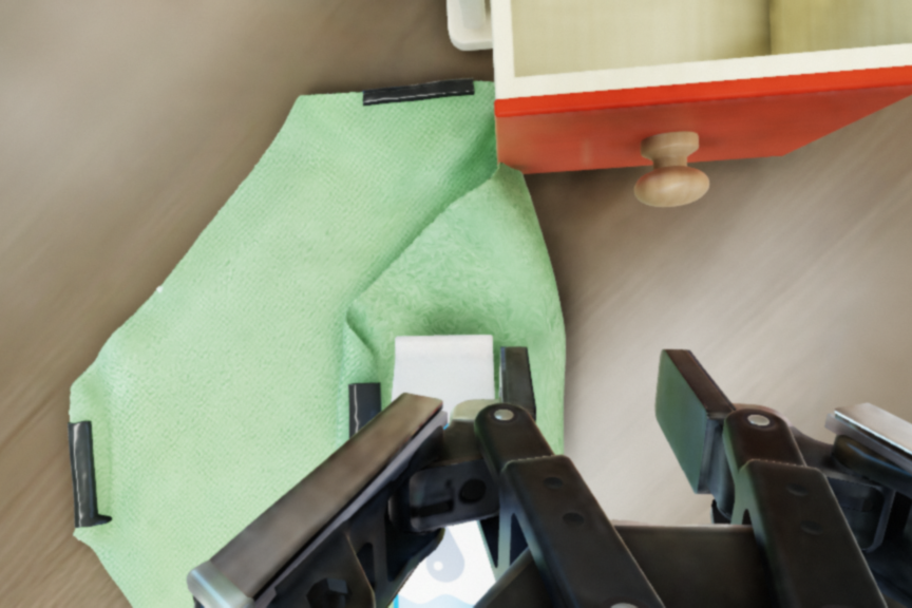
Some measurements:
[request] Sideways move to line up with point (302, 464), please. Answer in cm. Round it.
[reply] 11 left
[request] What lateral correction lines the TCP up with point (23, 318), in cm? Round it.
[reply] 24 left
[request] You're looking through the wrist camera. How would you move to aim straight at point (374, 5), in cm? Round it.
[reply] 8 left / 11 up
[request] How far up or down in the gripper frame must the TCP shift to be aligned with point (302, 464), in cm? Round it.
[reply] 8 down
